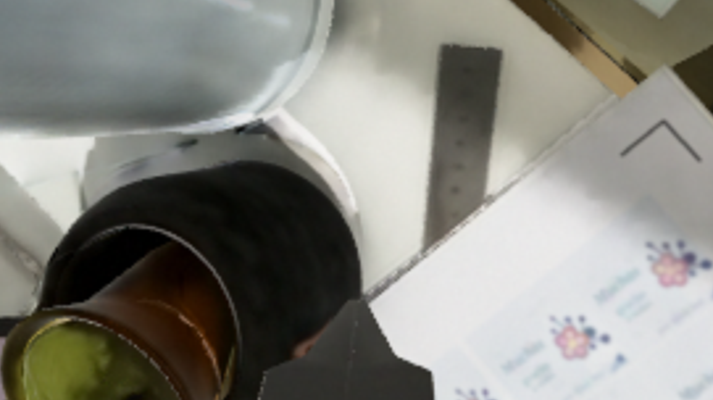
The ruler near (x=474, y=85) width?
~2.5 centimetres

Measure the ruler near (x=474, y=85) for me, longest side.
~7.8 centimetres

